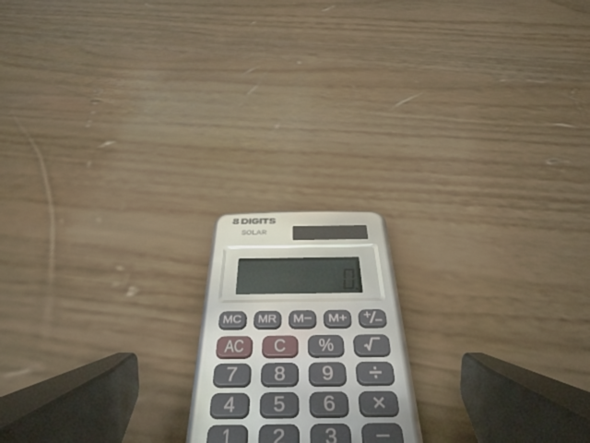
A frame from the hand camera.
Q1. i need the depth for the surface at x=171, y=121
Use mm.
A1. 202 millimeters

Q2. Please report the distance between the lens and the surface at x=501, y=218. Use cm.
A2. 16.5 centimeters

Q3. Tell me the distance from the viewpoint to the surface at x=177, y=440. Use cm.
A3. 12.0 centimeters

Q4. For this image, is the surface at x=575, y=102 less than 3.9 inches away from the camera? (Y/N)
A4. N

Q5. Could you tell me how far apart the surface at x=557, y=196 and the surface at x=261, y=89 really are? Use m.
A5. 0.128 meters

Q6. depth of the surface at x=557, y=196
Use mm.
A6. 172 millimeters

